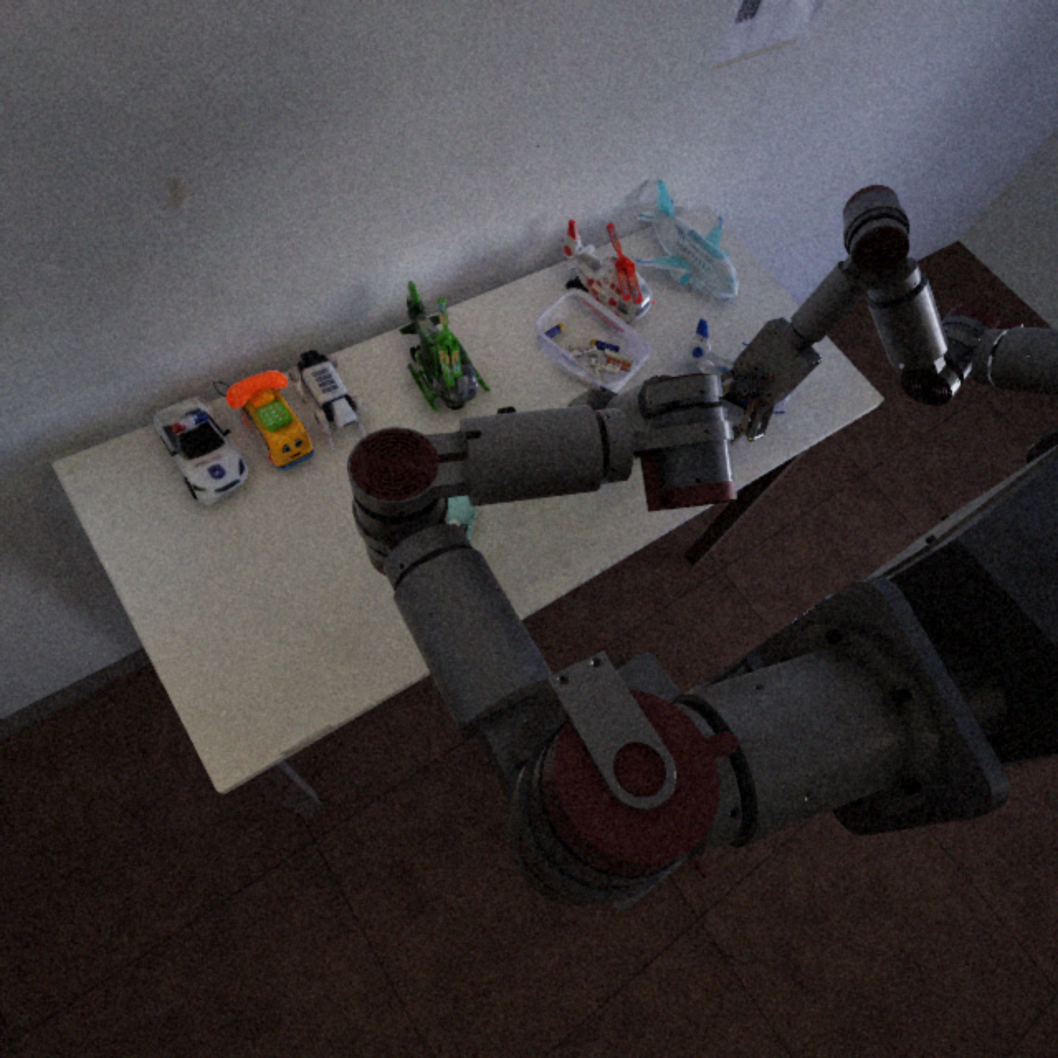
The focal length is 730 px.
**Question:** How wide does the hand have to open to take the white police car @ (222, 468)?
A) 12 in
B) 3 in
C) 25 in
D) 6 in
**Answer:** B

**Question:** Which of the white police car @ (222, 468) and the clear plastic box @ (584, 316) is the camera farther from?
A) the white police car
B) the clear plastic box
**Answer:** B

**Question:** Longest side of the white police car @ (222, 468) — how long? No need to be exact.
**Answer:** 6 in

